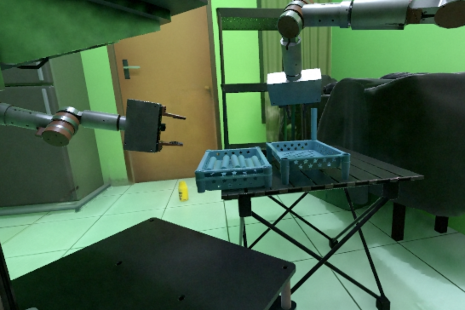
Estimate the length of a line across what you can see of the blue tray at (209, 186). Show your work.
Actual size: about 18.1 cm
Opposite edges: (196, 185), (271, 179)
Apparent size = sqrt((271 - 196)^2 + (185 - 179)^2) = 75 px
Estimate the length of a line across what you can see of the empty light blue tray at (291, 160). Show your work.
Actual size: about 22.0 cm
Opposite edges: (274, 157), (345, 152)
Apparent size = sqrt((345 - 274)^2 + (157 - 152)^2) = 71 px
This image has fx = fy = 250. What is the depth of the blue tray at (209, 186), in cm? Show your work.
Depth = focal length * actual size / apparent size = 250 * 18.1 / 75 = 60.3 cm
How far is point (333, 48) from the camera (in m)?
2.401
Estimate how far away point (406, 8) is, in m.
0.450
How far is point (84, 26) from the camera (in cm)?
30.5
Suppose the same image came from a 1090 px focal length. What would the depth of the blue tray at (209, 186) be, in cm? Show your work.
Depth = focal length * actual size / apparent size = 1090 * 18.1 / 75 = 263.1 cm
